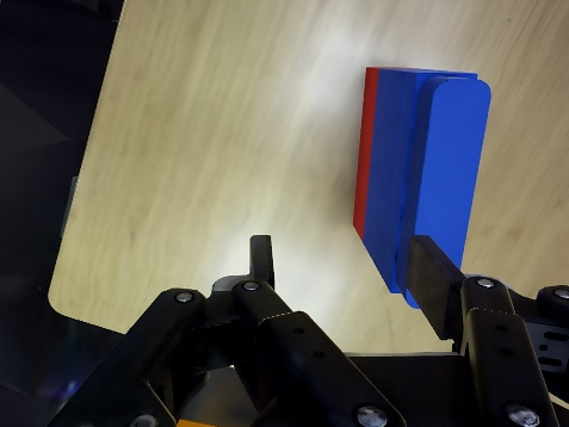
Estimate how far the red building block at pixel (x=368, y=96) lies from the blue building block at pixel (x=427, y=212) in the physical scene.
13 centimetres

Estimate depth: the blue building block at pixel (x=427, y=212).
23 centimetres

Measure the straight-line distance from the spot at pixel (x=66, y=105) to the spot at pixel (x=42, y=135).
10 centimetres

